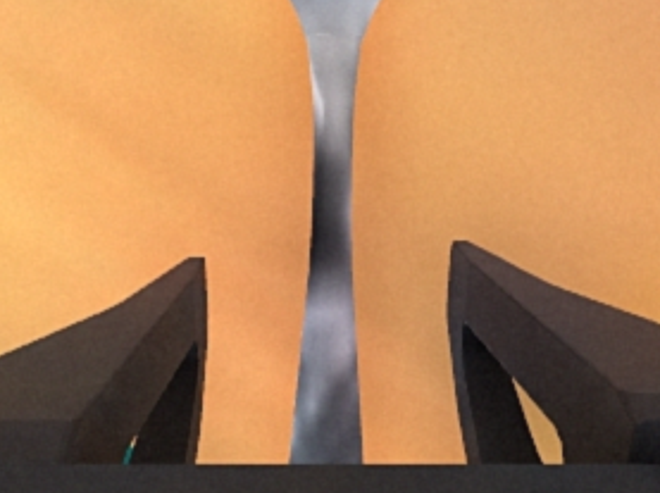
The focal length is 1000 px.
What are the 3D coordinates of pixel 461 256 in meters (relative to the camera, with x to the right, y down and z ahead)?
(0.019, 0.001, 0.148)

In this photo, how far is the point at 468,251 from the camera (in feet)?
0.484

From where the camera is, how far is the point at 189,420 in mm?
145

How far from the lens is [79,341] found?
4.30 inches

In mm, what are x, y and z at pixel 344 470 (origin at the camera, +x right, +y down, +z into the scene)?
(1, 17, 81)

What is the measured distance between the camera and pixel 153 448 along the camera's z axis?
0.467 ft

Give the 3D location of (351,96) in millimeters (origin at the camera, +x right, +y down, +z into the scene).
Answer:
(3, -23, 150)

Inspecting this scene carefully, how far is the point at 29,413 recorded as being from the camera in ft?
0.286

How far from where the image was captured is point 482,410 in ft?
0.472

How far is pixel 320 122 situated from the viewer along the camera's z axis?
0.150 meters

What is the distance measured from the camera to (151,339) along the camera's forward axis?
11.4 centimetres

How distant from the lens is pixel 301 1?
14.9 cm
